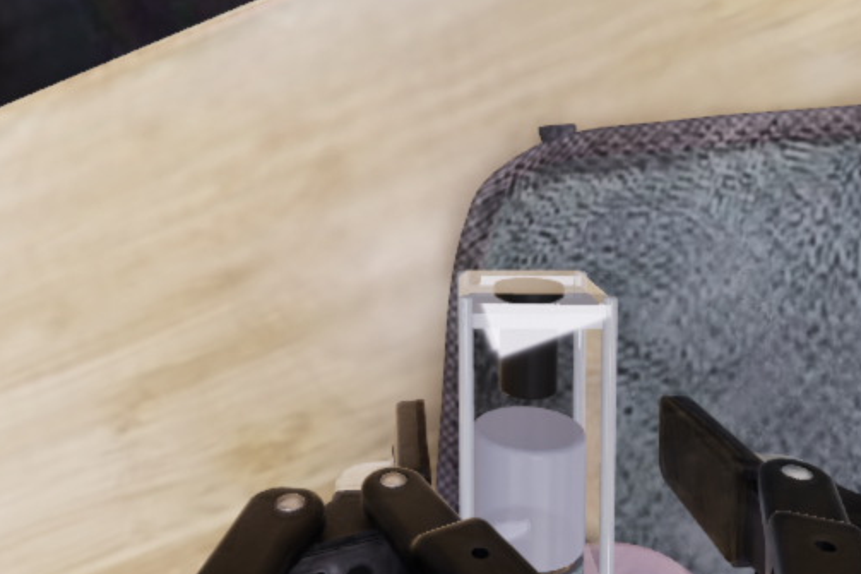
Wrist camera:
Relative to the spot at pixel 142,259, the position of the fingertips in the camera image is lower.
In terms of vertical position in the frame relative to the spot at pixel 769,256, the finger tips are further down.
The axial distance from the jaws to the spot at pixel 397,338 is 0.8 in.
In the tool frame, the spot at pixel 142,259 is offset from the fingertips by 4.4 in left, 1.6 in up and 0.9 in forward.
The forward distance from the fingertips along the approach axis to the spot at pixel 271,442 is 0.8 in.
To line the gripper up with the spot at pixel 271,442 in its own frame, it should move 3.0 in left and 0.6 in down.
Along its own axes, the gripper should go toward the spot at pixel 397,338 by 1.5 in left and 0.7 in up.
